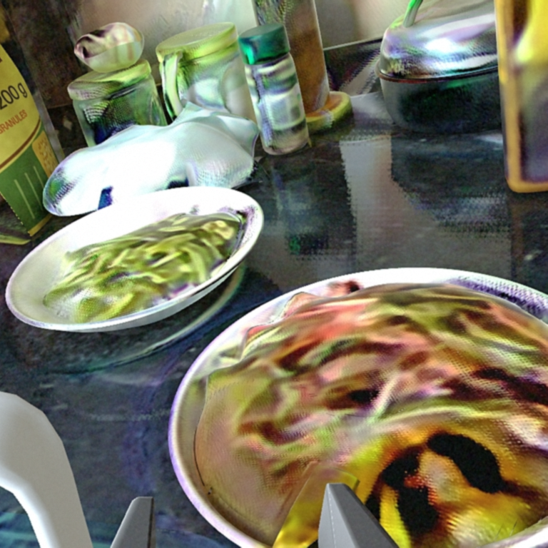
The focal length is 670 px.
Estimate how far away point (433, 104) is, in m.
0.518
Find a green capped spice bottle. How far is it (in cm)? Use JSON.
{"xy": [282, 78], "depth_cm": 56.3}
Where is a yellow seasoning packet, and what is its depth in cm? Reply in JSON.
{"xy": [1, 146], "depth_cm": 60.7}
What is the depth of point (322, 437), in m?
0.236
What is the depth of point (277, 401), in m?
0.263
